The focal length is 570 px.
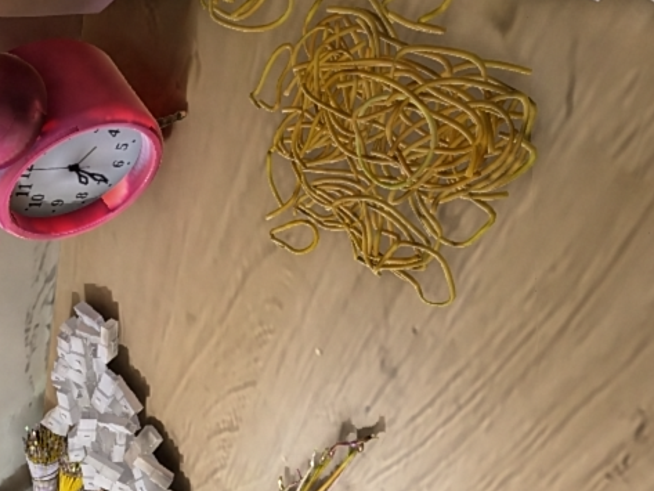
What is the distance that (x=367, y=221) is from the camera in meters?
0.250

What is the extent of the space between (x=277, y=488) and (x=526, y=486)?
138 mm

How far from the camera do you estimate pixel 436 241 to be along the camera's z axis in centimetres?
24.4

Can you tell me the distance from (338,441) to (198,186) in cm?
15.1

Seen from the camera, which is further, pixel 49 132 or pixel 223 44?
pixel 223 44

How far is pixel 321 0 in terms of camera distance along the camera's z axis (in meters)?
0.232

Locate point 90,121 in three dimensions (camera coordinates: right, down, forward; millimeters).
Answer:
(-98, -52, 223)

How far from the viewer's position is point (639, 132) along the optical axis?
0.207 m

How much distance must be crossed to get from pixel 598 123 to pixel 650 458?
122 mm

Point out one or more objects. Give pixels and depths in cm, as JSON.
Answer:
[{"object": "pink alarm clock", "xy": [82, 165], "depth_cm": 26.0}]

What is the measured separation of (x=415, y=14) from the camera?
0.735 feet

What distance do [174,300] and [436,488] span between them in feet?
0.546

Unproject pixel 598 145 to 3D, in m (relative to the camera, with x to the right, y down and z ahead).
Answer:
(0.085, -0.033, 0.213)

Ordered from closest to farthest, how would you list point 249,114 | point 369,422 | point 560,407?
point 560,407, point 249,114, point 369,422

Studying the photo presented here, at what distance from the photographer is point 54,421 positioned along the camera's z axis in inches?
15.97

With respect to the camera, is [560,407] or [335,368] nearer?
[560,407]

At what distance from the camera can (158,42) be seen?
279 millimetres

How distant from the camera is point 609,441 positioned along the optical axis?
240 millimetres
